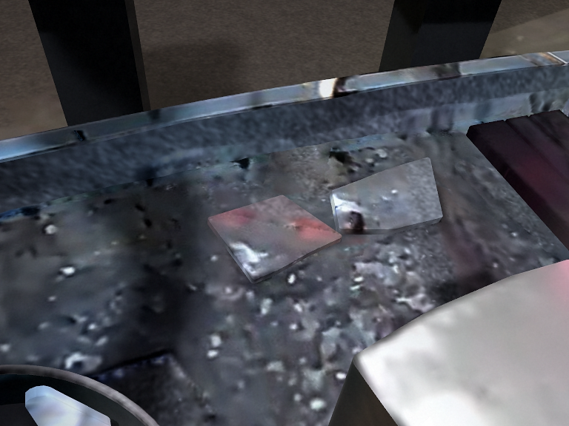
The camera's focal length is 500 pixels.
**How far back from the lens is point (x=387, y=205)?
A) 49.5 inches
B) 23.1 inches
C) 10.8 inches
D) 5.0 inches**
B

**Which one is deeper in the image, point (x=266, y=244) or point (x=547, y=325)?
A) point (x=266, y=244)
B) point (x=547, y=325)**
A

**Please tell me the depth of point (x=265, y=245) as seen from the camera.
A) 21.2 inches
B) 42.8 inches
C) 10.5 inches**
A

